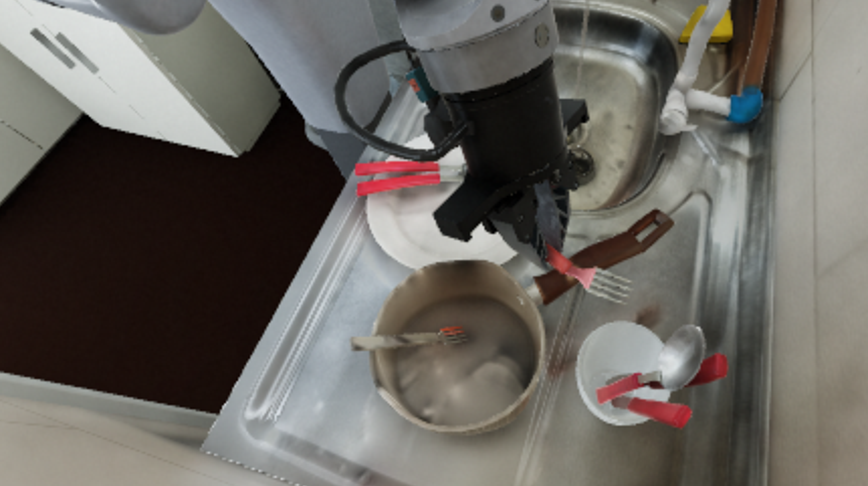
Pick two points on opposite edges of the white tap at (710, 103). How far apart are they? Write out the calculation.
Real span ≈ 12.5 cm
Edges: (668, 92), (754, 116)
Span in pixels = √((754 − 668)² + (116 − 92)²) = 89 px
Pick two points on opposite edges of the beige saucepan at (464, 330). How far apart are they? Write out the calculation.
Real span ≈ 19.1 cm
Edges: (425, 427), (493, 262)
Span in pixels = √((493 − 425)² + (427 − 262)²) = 178 px
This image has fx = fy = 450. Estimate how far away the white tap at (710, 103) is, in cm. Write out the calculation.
Distance = focal length × real span / span in pixels = 450 × 12.5 / 89 = 63.2 cm
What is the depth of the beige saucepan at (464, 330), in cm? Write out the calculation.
Distance = focal length × real span / span in pixels = 450 × 19.1 / 178 = 48.3 cm
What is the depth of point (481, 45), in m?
0.212
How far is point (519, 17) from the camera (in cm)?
20.7
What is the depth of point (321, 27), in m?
0.554
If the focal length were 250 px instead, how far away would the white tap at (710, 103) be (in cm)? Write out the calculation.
Distance = focal length × real span / span in pixels = 250 × 12.5 / 89 = 35.1 cm
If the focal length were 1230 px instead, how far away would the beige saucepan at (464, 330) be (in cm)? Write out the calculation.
Distance = focal length × real span / span in pixels = 1230 × 19.1 / 178 = 132.0 cm
